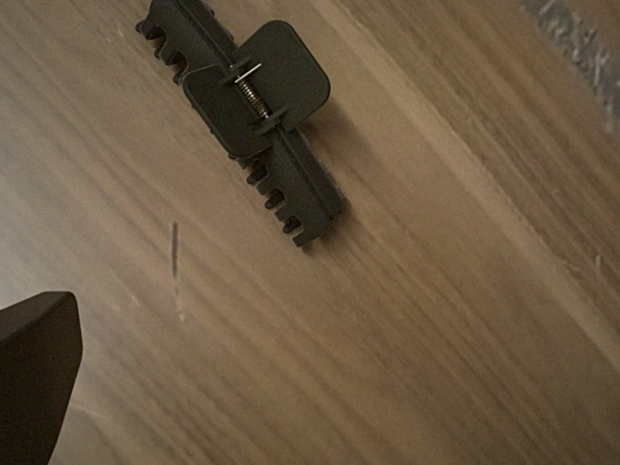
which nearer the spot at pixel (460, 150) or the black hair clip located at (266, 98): The black hair clip located at (266, 98).
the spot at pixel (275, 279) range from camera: 0.31 metres.
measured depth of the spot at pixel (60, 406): 0.10 metres.
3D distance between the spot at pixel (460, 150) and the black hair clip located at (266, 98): 0.10 metres.
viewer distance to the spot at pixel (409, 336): 0.32 metres.
